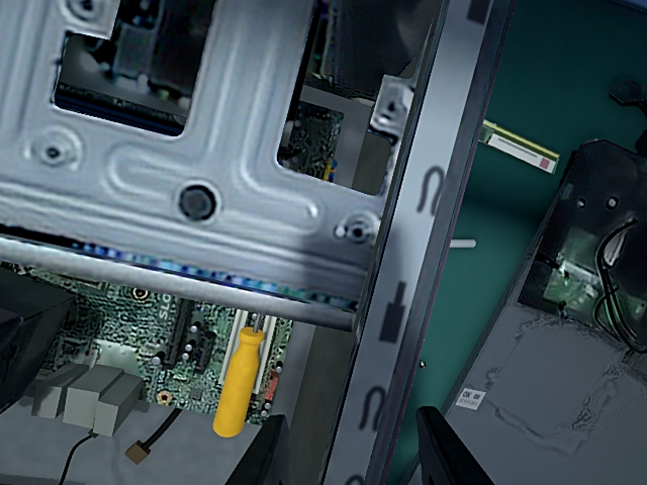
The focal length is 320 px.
In camera terms, does the TCP go up or down to point at the memory stick?
Answer:
up
If I'm the end effector, what's the offset to the spot at pixel [357, 83] from my fingertips? Give it in cm.
Answer:
1.0 centimetres right, 9.3 centimetres up, 17.9 centimetres forward
how much do we shift the wrist sideways to center the fingers on the black flat electronic box located at [554, 278]
Give it in cm.
Answer:
17.2 centimetres right
